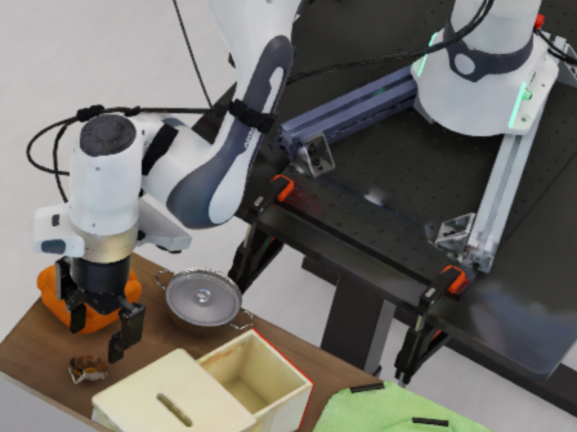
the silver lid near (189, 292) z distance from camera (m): 4.71
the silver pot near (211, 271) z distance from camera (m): 4.75
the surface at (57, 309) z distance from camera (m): 4.66
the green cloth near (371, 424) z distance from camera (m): 4.65
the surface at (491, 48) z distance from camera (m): 4.79
